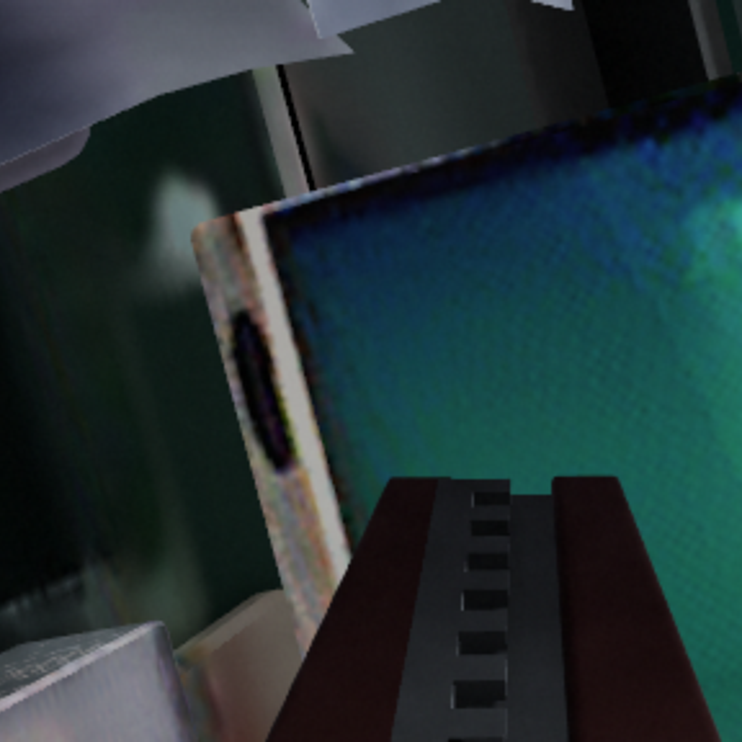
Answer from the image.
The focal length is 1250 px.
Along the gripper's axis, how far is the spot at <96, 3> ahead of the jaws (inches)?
1.8 inches.
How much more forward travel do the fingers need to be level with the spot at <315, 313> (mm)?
265 millimeters.
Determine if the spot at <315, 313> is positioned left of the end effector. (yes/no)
Yes.
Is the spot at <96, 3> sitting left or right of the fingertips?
Left.
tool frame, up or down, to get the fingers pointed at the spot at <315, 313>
Down.
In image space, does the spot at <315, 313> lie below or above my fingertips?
Above.
